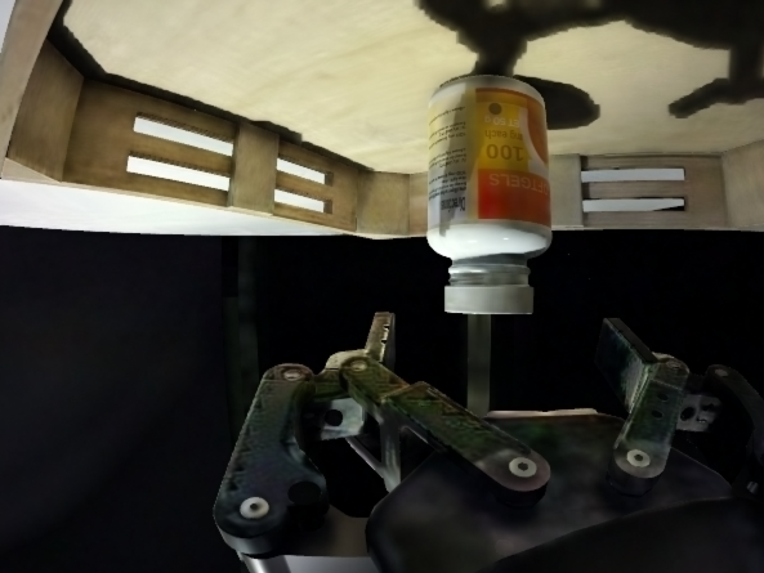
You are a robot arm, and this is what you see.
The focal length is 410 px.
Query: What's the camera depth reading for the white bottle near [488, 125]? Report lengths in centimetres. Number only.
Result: 15.0
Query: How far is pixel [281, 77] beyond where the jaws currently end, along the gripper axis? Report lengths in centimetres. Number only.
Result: 2.4
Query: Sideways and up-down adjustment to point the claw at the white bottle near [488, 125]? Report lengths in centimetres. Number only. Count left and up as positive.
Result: [0.5, 8.2]
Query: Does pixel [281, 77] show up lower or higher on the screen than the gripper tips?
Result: higher
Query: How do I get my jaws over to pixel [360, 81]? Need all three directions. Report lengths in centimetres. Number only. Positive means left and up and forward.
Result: [5.9, 10.3, 3.2]
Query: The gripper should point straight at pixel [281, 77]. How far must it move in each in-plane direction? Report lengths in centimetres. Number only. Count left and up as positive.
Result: [9.3, 10.7]
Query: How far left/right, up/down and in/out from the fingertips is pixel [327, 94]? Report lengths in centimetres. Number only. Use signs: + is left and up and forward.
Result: [7.7, 9.9, 4.2]
